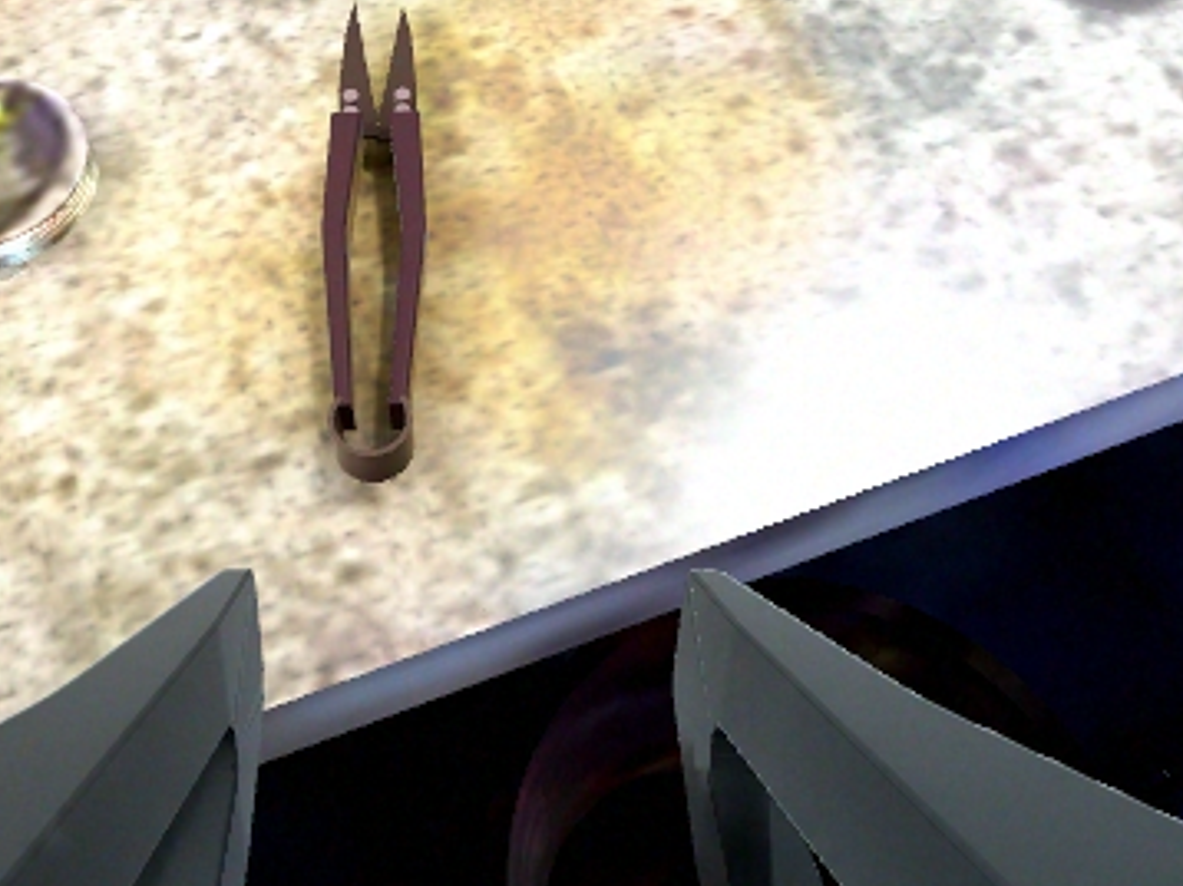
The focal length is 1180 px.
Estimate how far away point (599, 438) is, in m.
0.202
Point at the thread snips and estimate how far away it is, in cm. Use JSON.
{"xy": [348, 147], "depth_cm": 21.7}
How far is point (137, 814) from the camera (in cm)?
7.0
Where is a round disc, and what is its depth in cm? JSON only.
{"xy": [11, 183], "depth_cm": 21.8}
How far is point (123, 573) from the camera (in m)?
0.193
